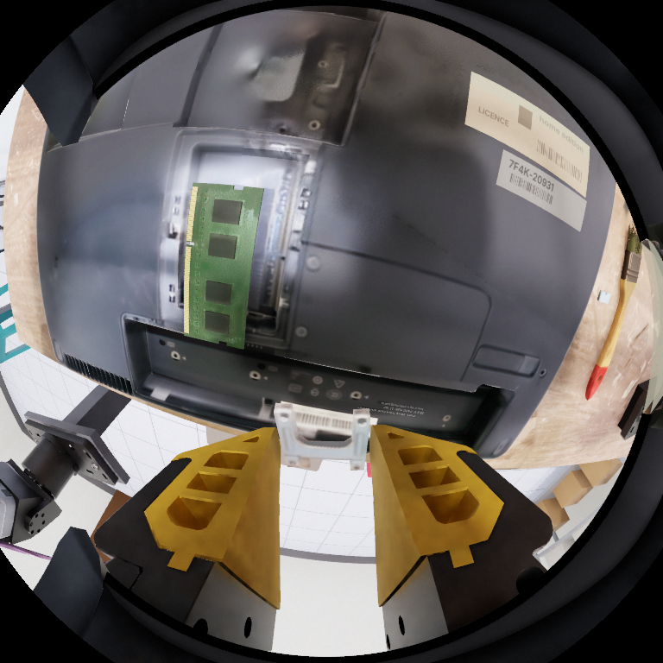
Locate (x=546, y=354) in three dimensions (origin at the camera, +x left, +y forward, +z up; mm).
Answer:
(-116, 115, -12)

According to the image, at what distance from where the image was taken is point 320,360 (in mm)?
119

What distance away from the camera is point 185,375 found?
14.6cm

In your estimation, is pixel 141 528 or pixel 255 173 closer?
pixel 141 528

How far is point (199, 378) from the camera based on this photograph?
146 mm

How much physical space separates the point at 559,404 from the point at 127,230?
12.50 inches

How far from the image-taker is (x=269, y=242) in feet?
0.347

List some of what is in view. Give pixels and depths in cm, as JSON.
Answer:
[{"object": "small silver bracket", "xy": [290, 442], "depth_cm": 8.9}, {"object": "wooden brush", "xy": [631, 280], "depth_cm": 11.4}, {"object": "green ram module", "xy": [216, 303], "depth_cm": 10.7}]

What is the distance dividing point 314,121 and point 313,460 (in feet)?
2.168

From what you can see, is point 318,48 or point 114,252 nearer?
point 318,48

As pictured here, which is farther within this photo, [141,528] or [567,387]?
[567,387]

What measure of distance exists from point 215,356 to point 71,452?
0.286m

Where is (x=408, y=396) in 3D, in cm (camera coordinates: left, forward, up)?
(-4.4, 14.7, -3.7)

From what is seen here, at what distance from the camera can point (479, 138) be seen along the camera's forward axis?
77mm

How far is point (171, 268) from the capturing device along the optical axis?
4.08 inches

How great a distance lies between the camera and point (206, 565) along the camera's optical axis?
0.028 m

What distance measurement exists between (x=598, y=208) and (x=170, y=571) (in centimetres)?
19.6

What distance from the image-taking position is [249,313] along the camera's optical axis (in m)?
0.119
